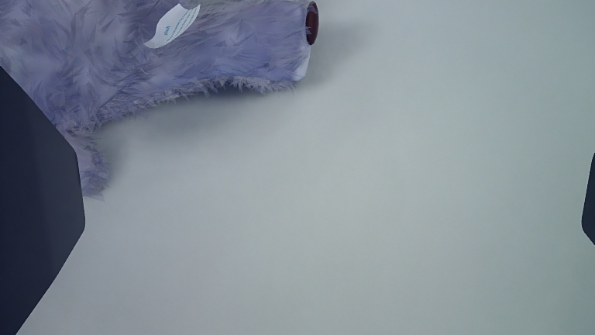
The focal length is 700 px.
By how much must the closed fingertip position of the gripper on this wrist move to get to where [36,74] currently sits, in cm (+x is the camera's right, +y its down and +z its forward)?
(-10.2, -3.7, 16.3)

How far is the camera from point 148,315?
0.320 meters

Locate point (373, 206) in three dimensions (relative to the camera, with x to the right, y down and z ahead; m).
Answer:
(0.036, 0.019, 0.332)

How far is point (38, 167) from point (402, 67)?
0.298 m

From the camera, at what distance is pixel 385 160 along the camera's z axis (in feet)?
1.121

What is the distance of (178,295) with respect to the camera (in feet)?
1.059

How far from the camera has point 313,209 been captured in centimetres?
33.4

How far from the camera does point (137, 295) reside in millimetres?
324

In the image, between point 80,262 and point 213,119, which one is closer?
point 80,262

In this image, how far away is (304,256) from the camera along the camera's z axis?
32.5cm

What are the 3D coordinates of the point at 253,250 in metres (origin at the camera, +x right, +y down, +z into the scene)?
(-0.021, 0.039, 0.329)

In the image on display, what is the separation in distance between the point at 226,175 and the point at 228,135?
0.073ft

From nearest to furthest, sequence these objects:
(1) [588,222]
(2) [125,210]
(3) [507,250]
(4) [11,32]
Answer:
(1) [588,222] < (4) [11,32] < (3) [507,250] < (2) [125,210]

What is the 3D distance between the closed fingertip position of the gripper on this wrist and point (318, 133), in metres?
0.255

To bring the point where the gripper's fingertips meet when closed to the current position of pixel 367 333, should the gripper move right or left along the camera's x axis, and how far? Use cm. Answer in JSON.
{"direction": "right", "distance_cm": 2.6}

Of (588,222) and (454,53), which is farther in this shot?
(454,53)

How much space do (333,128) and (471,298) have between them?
0.106 meters

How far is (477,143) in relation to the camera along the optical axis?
1.120 ft

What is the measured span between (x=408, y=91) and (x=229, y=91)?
9.2 centimetres

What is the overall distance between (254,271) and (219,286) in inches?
0.69

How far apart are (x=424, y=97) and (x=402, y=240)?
0.251 feet

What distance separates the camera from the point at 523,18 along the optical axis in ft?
1.208

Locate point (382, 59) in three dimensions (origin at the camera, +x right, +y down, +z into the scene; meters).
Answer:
(0.044, -0.056, 0.365)

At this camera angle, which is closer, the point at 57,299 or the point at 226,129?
the point at 57,299

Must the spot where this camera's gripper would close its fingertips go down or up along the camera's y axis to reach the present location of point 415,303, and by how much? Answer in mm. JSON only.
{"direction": "down", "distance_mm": 58}

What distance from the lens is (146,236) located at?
0.336 meters

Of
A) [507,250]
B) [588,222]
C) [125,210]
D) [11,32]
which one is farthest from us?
[125,210]
